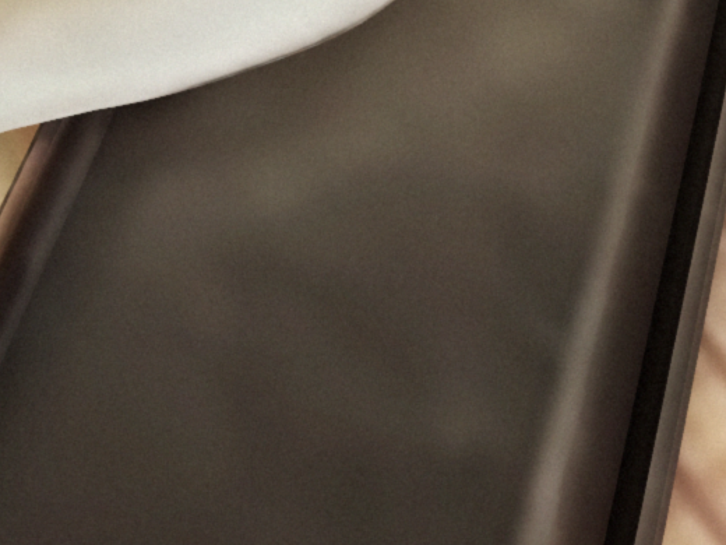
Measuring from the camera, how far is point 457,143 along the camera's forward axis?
21.3cm

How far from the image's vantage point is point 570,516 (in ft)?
0.590

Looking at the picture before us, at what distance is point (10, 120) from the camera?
0.658 ft

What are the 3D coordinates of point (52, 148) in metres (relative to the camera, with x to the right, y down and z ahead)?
(-0.039, -0.015, 0.203)

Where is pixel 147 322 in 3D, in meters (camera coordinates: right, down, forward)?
(-0.026, 0.006, 0.196)

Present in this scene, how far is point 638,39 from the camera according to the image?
0.224 meters

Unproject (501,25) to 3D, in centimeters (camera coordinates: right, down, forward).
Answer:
(1.9, -3.4, 22.6)

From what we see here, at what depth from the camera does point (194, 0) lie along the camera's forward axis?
19.9 cm

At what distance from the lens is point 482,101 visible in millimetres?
217

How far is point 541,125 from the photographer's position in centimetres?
21.5

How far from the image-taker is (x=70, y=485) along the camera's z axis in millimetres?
182

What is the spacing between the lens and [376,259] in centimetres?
20.1
